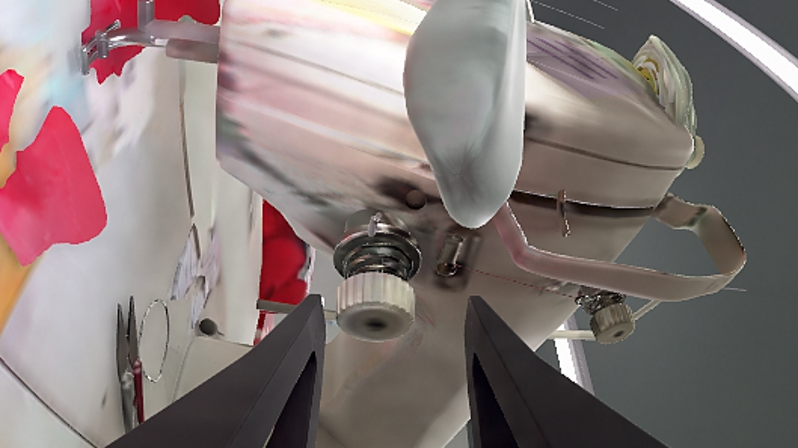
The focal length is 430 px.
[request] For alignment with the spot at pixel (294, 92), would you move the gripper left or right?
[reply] left
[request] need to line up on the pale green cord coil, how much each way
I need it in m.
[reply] right: 0.092m, up: 0.054m
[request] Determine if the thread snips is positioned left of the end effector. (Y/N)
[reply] Y
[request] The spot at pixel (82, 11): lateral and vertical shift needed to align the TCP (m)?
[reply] left: 0.107m, up: 0.084m
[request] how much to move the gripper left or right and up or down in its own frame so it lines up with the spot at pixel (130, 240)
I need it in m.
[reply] left: 0.138m, down: 0.028m
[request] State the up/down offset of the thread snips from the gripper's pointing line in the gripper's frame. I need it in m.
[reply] down: 0.086m
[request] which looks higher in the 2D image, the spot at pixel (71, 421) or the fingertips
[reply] the fingertips
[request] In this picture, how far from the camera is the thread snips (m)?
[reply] 0.175m
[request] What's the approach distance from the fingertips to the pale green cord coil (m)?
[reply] 0.047m
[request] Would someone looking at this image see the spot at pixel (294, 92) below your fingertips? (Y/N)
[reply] N
